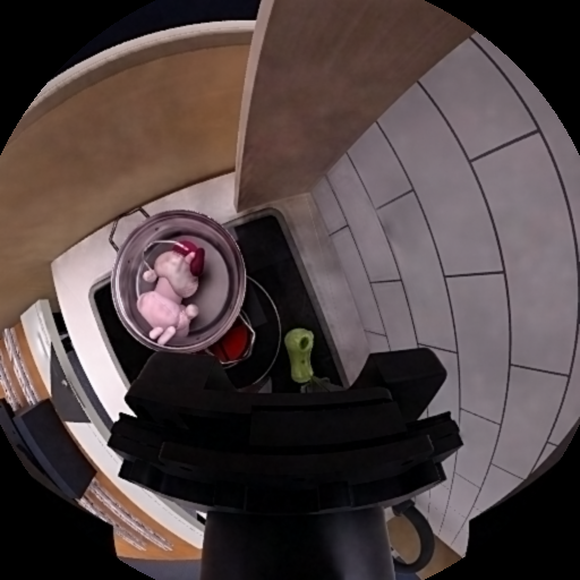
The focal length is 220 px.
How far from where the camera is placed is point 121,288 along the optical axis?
124mm

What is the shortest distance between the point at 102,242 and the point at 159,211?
2.40 inches

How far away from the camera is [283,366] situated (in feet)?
0.58

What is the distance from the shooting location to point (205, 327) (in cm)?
15.8

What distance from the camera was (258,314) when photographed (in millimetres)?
172

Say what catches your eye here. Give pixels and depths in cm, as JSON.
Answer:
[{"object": "green toy", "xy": [298, 351], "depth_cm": 16.0}]

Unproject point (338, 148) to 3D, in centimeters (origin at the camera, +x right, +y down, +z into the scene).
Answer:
(3.0, -8.7, 11.4)

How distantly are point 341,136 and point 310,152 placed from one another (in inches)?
0.81

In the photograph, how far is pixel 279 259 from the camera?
0.582ft

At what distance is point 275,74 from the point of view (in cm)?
4.7

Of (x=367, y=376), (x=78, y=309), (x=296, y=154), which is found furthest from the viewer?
(x=78, y=309)

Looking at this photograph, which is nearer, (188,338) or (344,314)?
(188,338)

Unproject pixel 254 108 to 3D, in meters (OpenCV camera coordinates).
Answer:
(-0.013, -0.068, 0.062)

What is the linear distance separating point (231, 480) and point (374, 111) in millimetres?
143

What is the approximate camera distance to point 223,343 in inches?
6.48

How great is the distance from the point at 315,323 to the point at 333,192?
109mm

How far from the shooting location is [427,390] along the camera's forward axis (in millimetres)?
45

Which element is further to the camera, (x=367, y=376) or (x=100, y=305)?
(x=100, y=305)
